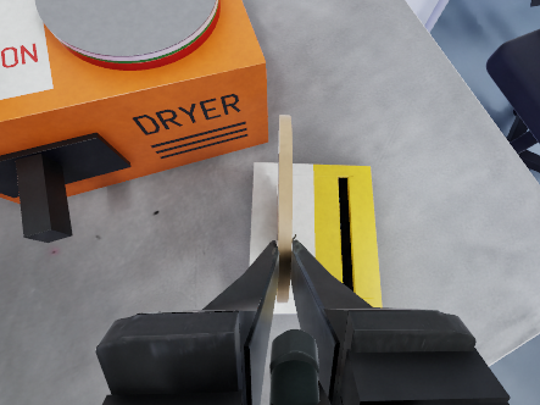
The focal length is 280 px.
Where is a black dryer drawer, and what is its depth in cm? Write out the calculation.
Pixel: (38, 211)
Opposite edges: (50, 142), (72, 235)
Size in pixels = √((72 − 50)² + (235 − 142)²) = 96 px
Real size ≈ 6.4 cm
Depth = focal length × real size ÷ size in pixels = 280 × 6.4 ÷ 96 = 18.7 cm
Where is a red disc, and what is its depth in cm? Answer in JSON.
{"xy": [187, 49], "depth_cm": 18.3}
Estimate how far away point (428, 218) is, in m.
0.282
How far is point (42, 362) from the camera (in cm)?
22.1
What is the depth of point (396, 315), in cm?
6.1
